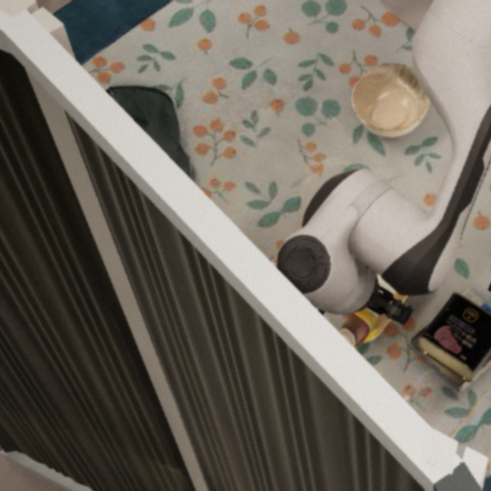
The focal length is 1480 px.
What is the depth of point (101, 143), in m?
1.064
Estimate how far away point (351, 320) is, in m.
2.061
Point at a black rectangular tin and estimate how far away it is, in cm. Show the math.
Pixel: (461, 321)
Edges: (440, 365), (482, 309)
Size in pixels = √((482 − 440)² + (365 − 309)²) = 70 px
True size ≈ 10.1 cm
Depth = focal length × true size / size in pixels = 1480 × 10.1 / 70 = 213.5 cm
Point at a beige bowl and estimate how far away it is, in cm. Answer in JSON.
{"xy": [395, 89], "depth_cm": 226.4}
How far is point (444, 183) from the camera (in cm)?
172.1
